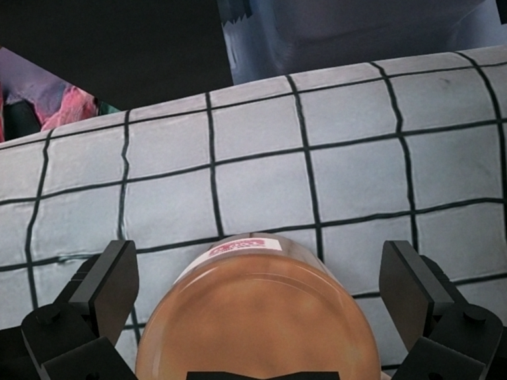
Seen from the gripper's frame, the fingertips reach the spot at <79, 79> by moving six inches to the left, two inches up and nine inches forward.
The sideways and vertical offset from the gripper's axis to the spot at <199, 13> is two inches to the left and four inches up.
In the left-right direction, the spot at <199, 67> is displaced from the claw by two inches to the left.
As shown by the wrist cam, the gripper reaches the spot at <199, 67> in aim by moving up.
